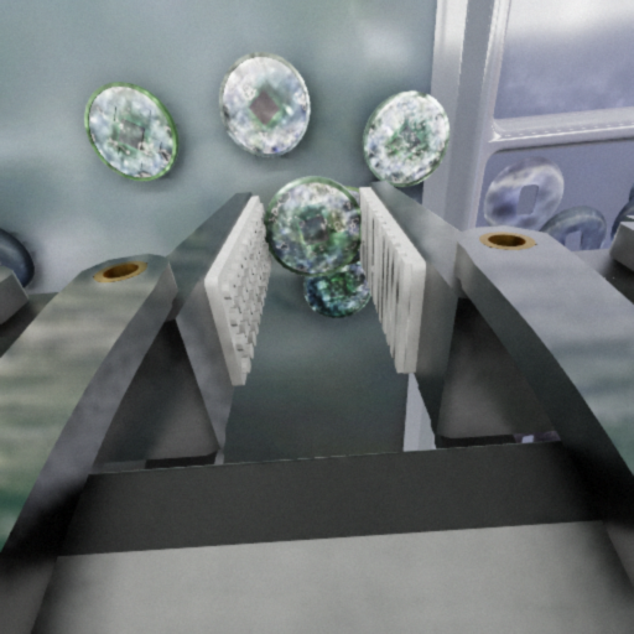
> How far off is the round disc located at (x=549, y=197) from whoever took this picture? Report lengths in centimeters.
Its depth is about 12.4 cm.
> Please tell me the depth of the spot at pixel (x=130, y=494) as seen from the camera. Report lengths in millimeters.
Roughly 22 mm.
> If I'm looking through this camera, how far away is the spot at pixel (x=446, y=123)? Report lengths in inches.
4.4 in from the camera.
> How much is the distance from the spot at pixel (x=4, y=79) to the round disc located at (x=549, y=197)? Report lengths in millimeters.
Around 184 mm, point to point.
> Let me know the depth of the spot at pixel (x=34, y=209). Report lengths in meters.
The spot at pixel (x=34, y=209) sits about 0.129 m away.
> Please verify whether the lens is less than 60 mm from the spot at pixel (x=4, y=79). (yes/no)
No
